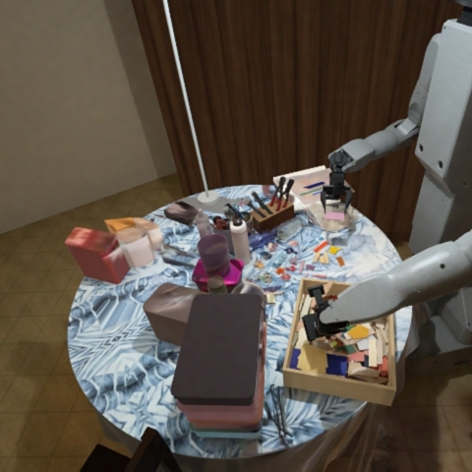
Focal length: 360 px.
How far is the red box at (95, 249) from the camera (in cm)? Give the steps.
Actual size ~ 24.2 cm
Edges: (83, 228), (116, 284)
Size in pixels = sqrt((116 - 83)**2 + (284 - 228)**2) = 65 px
Distance = focal length * actual size / size in pixels = 360 * 24.2 / 65 = 134.0 cm
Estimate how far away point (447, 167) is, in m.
1.134
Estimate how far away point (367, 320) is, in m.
0.772
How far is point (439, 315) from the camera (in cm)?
175.6
